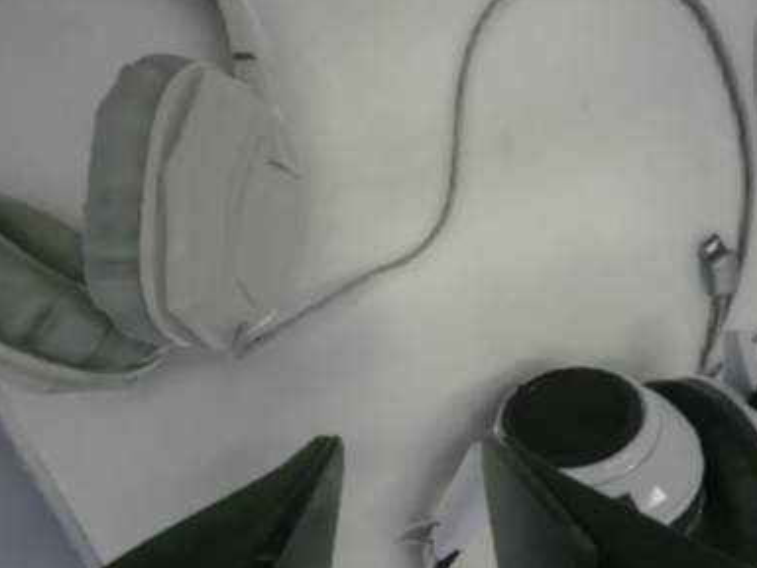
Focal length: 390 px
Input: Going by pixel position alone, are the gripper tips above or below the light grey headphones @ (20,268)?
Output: below
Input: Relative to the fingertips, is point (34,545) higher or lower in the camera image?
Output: lower
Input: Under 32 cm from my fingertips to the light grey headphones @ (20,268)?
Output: yep
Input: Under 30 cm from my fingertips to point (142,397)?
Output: yep
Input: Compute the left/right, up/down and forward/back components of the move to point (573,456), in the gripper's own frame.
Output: right 7.0 cm, down 1.1 cm and forward 5.2 cm
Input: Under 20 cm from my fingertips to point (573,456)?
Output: yep
